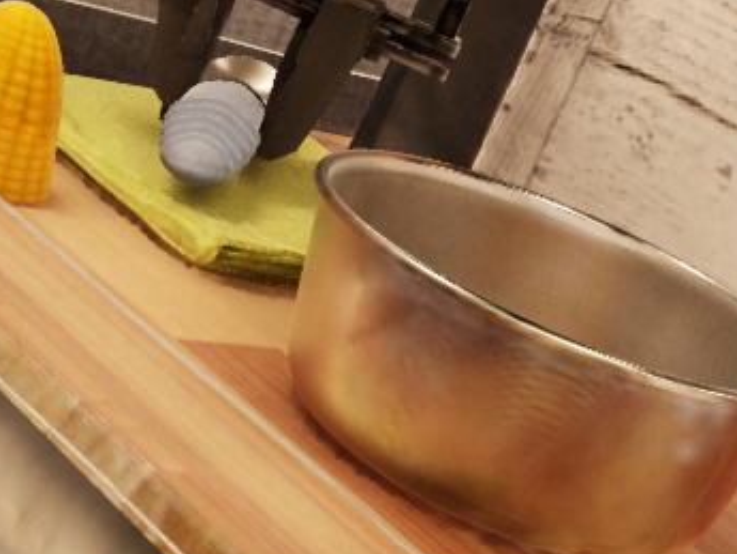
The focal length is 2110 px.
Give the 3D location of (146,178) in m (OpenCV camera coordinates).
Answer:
(-0.055, -0.024, 0.521)

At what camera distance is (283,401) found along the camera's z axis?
0.442 m

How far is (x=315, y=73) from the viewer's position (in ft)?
1.790

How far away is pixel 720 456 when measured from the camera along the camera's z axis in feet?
1.360

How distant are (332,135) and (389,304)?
298 mm

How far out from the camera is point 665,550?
427mm

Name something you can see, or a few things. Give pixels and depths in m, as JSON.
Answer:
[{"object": "blue handled spoon", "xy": [227, 95], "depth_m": 0.534}, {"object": "silver metal pot", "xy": [629, 366], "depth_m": 0.390}]

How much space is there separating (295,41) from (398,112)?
88 mm

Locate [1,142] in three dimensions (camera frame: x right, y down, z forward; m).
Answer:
(-0.085, -0.031, 0.486)

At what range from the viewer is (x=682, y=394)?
0.396m

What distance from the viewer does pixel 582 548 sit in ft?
1.362

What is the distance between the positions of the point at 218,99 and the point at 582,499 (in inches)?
6.61

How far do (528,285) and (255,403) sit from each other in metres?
0.094

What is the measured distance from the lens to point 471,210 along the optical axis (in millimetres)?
495

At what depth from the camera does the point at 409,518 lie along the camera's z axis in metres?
0.409
